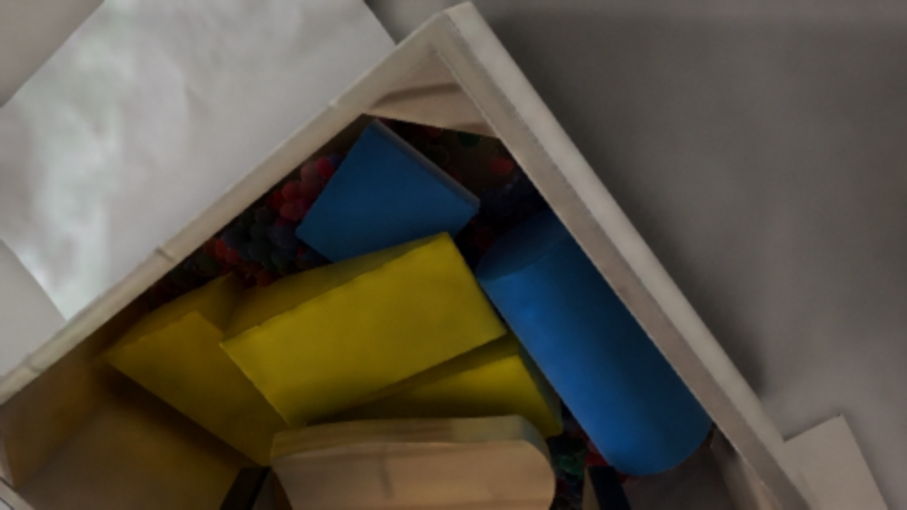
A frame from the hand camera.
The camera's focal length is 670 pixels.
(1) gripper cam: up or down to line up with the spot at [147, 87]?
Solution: Going by the hand-eye camera, the hand must shift toward the spot at [147, 87] up.
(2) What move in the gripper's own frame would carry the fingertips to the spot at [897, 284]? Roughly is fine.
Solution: The arm brings its fingertips to the spot at [897, 284] by translating the gripper 0.12 meters to the right, 0.05 meters up and 0.01 meters forward.
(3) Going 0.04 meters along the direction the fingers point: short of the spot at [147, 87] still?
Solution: no
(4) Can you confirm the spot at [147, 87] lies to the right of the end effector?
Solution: no
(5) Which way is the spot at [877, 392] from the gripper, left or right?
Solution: Aligning the TCP with the spot at [877, 392] requires a shift to the right.
